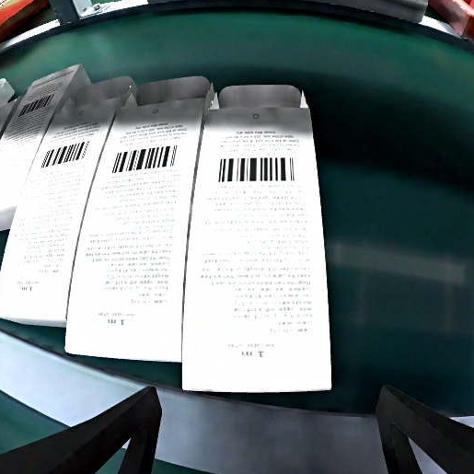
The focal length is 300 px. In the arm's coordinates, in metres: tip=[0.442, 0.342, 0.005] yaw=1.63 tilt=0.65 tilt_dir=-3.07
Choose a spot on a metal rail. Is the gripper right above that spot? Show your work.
Metal rail: pixel (215, 429)
Going straight down, the gripper lands at: (269, 393)
Error right in the picture ≈ -0.025 m
Error up in the picture ≈ -0.018 m
Picture right, in the arm's axes = (cos(yaw), sin(yaw)) = (cos(1.63), sin(1.63)) = (-0.059, 0.998)
Picture up, in the arm's axes = (-sin(yaw), cos(yaw)) = (-0.998, -0.059)
Move = error right * picture right + error up * picture up = -0.025 * (-0.059, 0.998) + (-0.018) * (-0.998, -0.059) = (0.019, -0.024) m
New position = tip + move = (0.442, 0.342) + (0.019, -0.024) = (0.461, 0.318) m
Length of the move = sqrt(0.019^2 + (-0.024)^2) = 0.031 m
Lined up (within 0.02 m)? 0.031 >= 0.02, so no
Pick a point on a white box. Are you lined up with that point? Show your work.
White box: pixel (246, 305)
Going straight down, the gripper lands at: (269, 393)
Error right in the picture ≈ -0.010 m
Error up in the picture ≈ 0.040 m
Picture right, in the arm's axes = (cos(yaw), sin(yaw)) = (cos(1.63), sin(1.63)) = (-0.059, 0.998)
Picture up, in the arm's axes = (-sin(yaw), cos(yaw)) = (-0.998, -0.059)
Move = error right * picture right + error up * picture up = -0.010 * (-0.059, 0.998) + 0.040 * (-0.998, -0.059) = (-0.039, -0.012) m
New position = tip + move = (0.442, 0.342) + (-0.039, -0.012) = (0.403, 0.330) m
Length of the move = sqrt((-0.039)^2 + (-0.012)^2) = 0.041 m
Lined up (within 0.02 m)? 0.041 >= 0.02, so no
